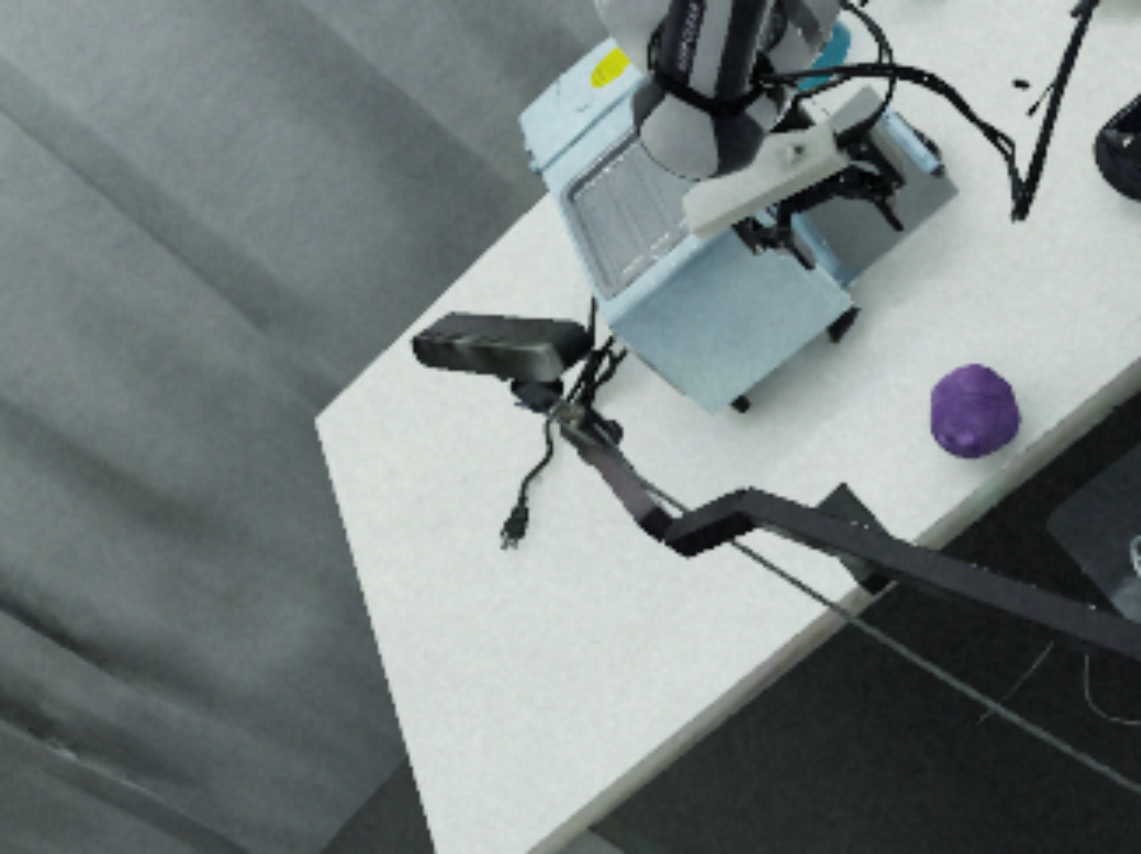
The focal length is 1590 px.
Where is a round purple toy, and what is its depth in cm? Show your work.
Pixel: (971, 421)
Endpoints: (976, 364), (976, 458)
Size in the image = 458 - 364 = 94 px
Real size ≈ 8.5 cm
Distance from the camera = focal length · real size / size in the image = 1590 · 8.5 / 94 = 143.8 cm
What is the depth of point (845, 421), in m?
1.54
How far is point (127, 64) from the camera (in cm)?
220.8
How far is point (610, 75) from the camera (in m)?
1.79
